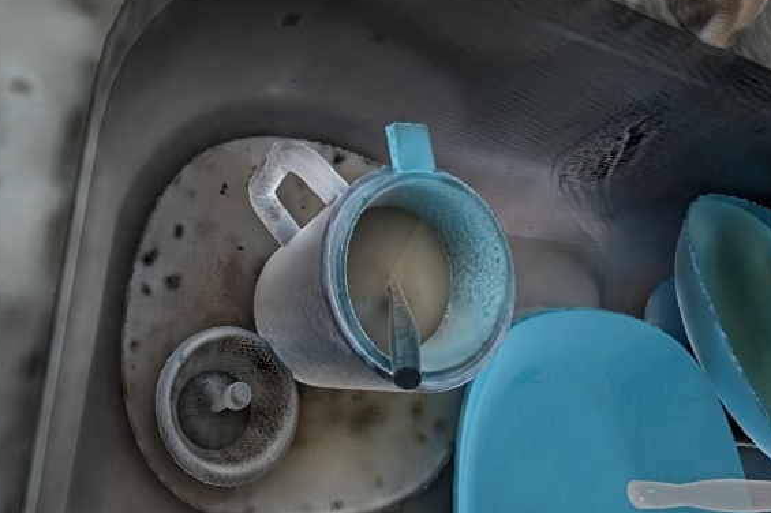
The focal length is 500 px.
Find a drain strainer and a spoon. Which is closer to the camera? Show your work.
Drain strainer: at (229, 403), depth ≈ 20.1 cm
Spoon: at (410, 364), depth ≈ 14.9 cm
Depths: 14.9 < 20.1
Closer: spoon
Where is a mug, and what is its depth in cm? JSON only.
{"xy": [300, 317], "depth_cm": 18.5}
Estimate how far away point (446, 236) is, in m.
0.218
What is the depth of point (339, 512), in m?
0.227
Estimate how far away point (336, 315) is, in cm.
16.1
